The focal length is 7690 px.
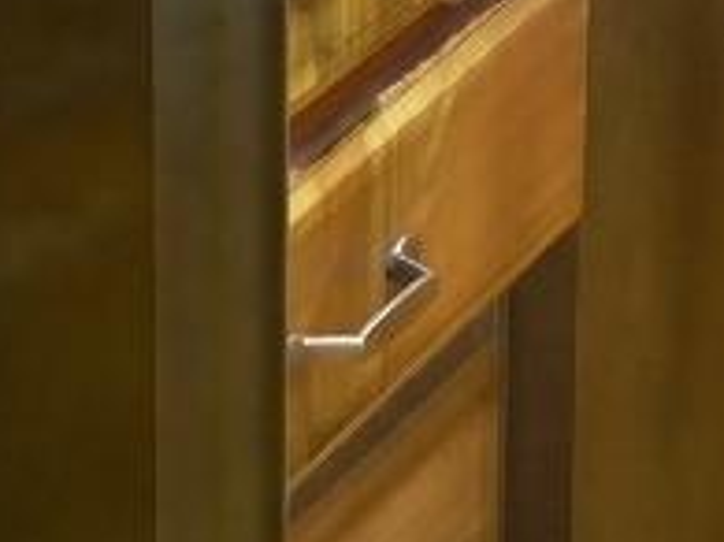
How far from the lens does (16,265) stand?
215.0 cm

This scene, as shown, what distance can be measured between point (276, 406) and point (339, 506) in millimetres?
490

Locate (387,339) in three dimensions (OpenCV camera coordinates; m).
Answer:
(0.009, 0.024, 2.694)

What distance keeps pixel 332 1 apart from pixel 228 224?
35.8 cm

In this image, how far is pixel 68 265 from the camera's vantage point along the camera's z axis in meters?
2.183

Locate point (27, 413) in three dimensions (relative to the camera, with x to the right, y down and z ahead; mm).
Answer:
(-95, 40, 2174)

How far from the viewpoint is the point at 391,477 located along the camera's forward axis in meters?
2.883

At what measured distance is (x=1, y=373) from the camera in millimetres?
2152

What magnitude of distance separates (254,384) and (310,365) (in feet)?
1.177

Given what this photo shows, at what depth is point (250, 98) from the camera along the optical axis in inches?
90.31

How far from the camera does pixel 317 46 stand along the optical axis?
8.649ft

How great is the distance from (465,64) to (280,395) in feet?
1.479

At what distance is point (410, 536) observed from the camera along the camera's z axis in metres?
2.911

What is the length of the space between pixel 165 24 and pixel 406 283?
52.8 cm

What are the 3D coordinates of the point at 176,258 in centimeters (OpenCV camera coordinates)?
(-5.5, -0.4, 225.8)

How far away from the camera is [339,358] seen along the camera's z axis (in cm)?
267.7

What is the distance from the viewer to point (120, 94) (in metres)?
2.198
